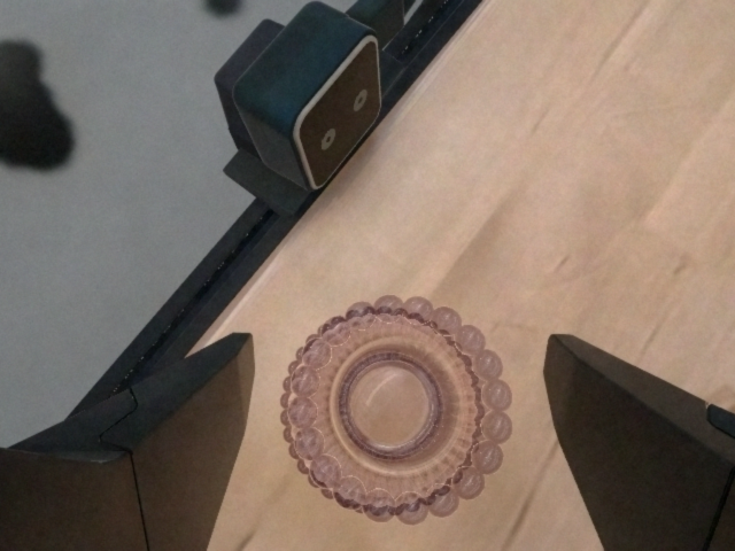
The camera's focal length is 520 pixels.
range to the pink glass candlestick holder at (402,436) (metres) = 0.11
point (153,141) z distance from camera (metres) = 1.10
point (148,339) observed depth (metres) = 0.19
camera depth of point (128,109) (metres) = 1.12
point (138,303) depth (from camera) (metres) = 1.01
point (40,328) depth (metres) = 1.00
point (727,343) observed depth (metres) = 0.19
point (141,232) camera distance (metres) = 1.05
